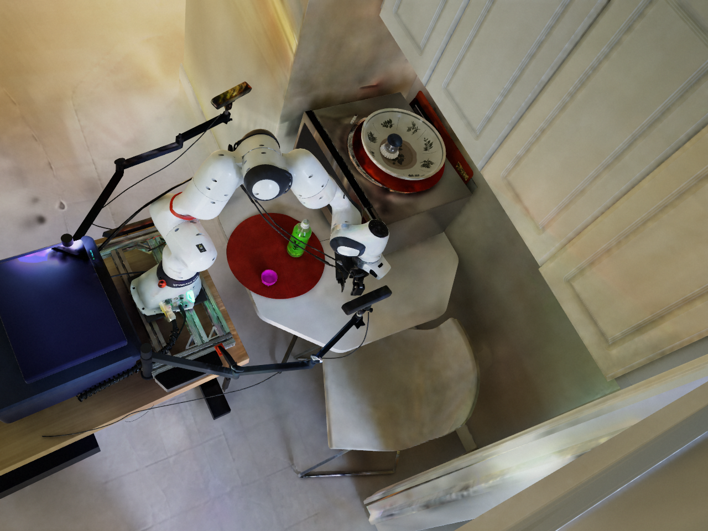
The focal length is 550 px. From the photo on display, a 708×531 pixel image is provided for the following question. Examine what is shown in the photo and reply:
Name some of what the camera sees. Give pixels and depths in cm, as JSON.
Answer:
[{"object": "chair", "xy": [379, 409], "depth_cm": 220.9}, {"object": "large bowl", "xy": [416, 155], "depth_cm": 211.2}, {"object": "cabinet door", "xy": [506, 63], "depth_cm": 143.9}]

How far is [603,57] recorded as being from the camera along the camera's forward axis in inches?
47.67

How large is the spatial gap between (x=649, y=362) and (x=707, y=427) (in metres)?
0.940

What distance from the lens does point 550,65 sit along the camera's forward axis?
1.323m

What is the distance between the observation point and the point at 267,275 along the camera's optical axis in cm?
204.1

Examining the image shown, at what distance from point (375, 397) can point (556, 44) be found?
1.456 m

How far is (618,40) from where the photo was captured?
117.1 cm

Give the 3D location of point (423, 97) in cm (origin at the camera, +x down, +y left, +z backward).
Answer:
(-69.4, -28.6, -228.7)

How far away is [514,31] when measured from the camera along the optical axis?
1.389 meters

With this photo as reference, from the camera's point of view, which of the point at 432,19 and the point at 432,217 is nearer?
the point at 432,19

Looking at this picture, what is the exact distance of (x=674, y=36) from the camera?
106.5cm

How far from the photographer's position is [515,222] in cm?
156.3

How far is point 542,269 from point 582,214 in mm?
213

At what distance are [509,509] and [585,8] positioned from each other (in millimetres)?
1142

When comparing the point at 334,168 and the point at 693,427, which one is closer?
the point at 693,427

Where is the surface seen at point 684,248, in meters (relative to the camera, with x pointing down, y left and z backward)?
(-0.036, -0.682, -1.145)

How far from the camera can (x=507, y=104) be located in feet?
4.833

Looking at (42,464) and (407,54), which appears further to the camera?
(42,464)
